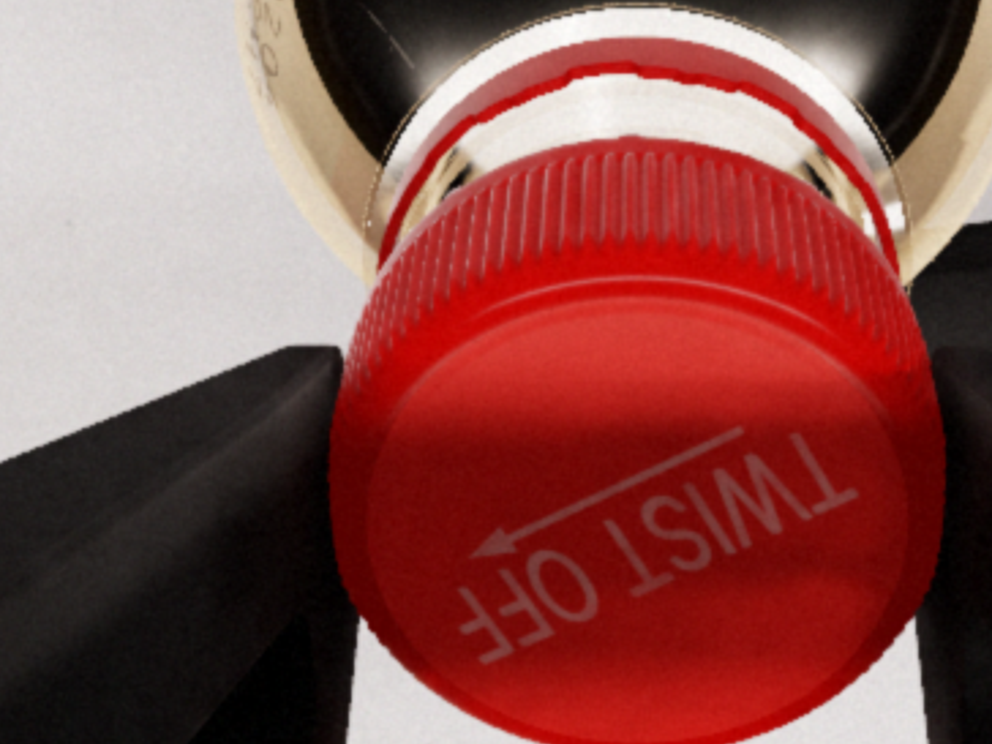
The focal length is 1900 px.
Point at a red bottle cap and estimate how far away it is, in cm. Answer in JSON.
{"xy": [630, 472], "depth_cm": 8.6}
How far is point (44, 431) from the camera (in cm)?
28.5
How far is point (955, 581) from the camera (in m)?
0.09
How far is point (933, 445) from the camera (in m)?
0.09
